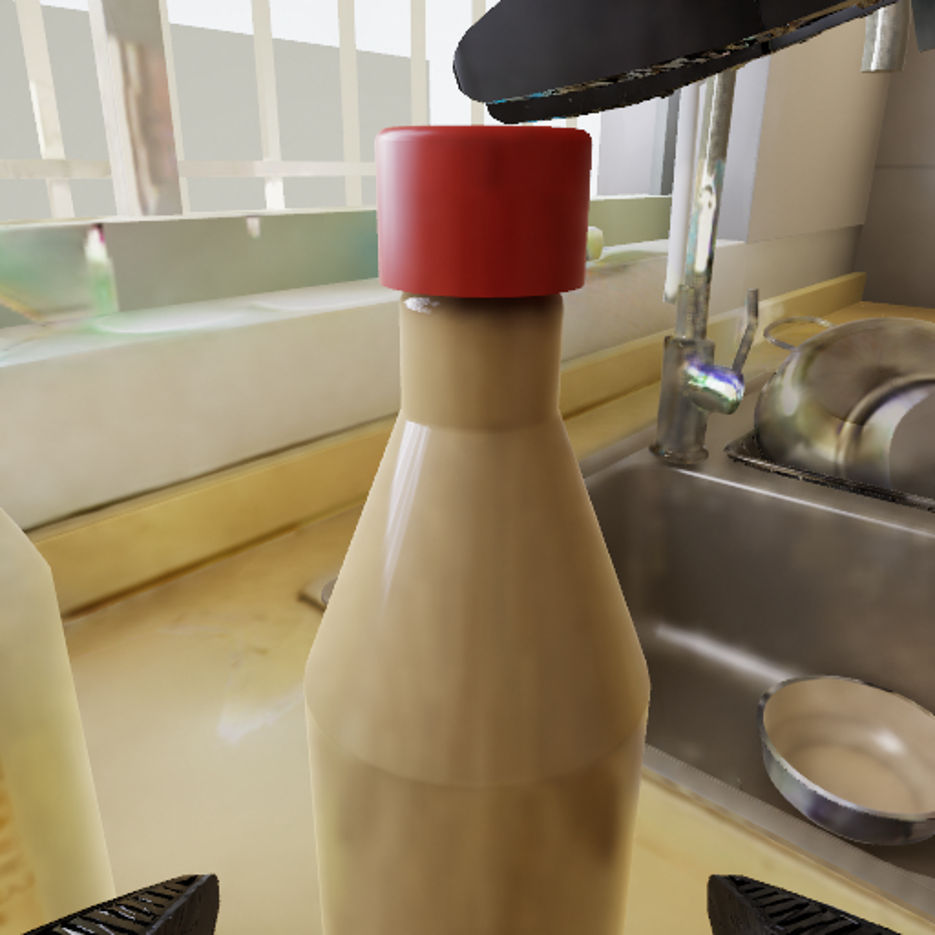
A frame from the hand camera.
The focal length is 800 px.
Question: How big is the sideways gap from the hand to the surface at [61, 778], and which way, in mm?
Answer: I'd say 101 millimetres to the left.

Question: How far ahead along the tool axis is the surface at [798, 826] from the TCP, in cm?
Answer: 12.6 centimetres along the approach axis.

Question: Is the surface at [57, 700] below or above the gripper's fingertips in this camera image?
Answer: The surface at [57, 700] appears above the gripper's fingertips in the camera image.

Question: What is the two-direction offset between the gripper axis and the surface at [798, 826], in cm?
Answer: It's 12.6 centimetres to the right and 6.0 centimetres down in the gripper's frame.

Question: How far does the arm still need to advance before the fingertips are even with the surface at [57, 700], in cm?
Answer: Close to 2.7 centimetres.

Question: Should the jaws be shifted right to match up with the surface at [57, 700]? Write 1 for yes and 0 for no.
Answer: 0

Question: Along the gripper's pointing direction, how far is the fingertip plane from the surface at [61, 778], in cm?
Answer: 2.7 centimetres or so.

